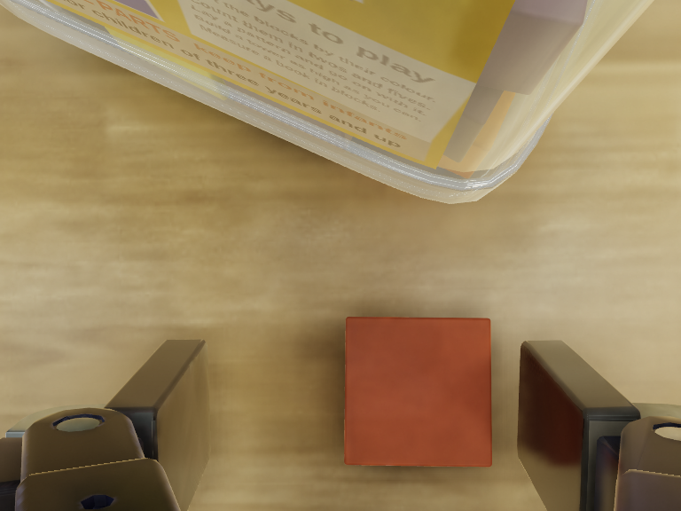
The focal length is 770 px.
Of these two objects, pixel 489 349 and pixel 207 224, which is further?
pixel 207 224

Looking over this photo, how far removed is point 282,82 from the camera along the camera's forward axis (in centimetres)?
11.7

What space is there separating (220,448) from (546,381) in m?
0.07

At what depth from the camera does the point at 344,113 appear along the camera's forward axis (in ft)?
0.39

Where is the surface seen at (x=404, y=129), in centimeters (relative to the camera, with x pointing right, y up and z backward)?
(0.9, 1.9, -11.3)

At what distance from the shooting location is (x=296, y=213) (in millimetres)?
161

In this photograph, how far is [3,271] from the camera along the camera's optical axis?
161mm

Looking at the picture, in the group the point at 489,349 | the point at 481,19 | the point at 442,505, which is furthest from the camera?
the point at 442,505

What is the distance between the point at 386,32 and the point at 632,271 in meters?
0.10

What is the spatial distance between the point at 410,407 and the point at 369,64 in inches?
2.50

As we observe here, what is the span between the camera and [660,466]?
7.6 cm

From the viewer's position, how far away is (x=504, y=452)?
0.15 metres

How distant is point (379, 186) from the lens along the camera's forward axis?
161 mm

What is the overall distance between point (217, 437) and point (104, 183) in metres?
0.06

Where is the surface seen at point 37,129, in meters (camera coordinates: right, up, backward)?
(-0.065, 0.027, -0.164)

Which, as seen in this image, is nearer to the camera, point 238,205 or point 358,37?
point 358,37

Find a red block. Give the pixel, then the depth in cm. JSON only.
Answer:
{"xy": [422, 392], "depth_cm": 13.2}

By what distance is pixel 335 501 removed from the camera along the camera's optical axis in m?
0.15
